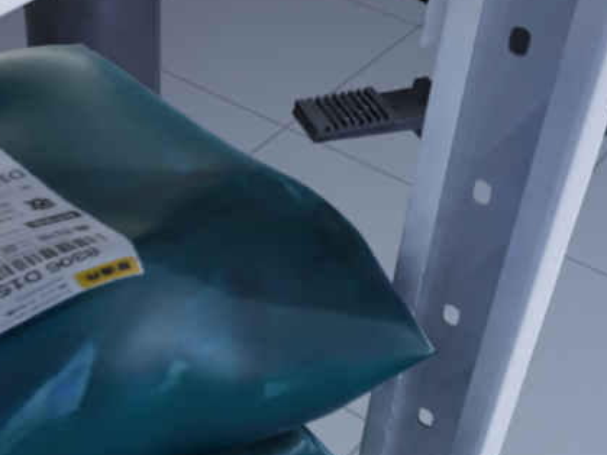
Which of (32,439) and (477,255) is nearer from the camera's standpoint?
(32,439)

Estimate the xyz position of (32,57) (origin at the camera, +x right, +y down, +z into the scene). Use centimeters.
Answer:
(-10.2, -6.4, 39.9)

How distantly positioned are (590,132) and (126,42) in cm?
94.5

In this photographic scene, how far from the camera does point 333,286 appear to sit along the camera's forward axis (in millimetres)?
340

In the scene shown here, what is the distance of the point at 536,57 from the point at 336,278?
0.304 ft

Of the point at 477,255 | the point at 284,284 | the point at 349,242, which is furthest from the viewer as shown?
the point at 477,255

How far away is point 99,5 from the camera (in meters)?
1.156

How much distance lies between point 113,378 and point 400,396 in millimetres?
198

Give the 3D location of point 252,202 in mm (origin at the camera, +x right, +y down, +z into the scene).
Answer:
(-16, -8, 346)

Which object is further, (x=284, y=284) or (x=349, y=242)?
(x=349, y=242)

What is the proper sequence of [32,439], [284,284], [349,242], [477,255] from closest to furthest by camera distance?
[32,439] < [284,284] < [349,242] < [477,255]

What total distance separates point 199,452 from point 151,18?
0.958m

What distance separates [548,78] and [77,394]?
173 mm

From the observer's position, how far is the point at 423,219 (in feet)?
1.176

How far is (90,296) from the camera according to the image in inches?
11.22

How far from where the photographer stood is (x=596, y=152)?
1.105 feet

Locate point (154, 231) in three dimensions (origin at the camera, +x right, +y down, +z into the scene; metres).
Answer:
(-0.044, 0.001, 0.316)

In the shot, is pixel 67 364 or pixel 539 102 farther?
pixel 539 102

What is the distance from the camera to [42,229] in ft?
1.015

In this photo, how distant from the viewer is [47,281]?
0.285 m

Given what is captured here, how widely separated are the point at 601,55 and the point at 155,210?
136 mm

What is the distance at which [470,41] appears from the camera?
0.313 m

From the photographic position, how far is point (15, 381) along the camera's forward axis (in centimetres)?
26.7
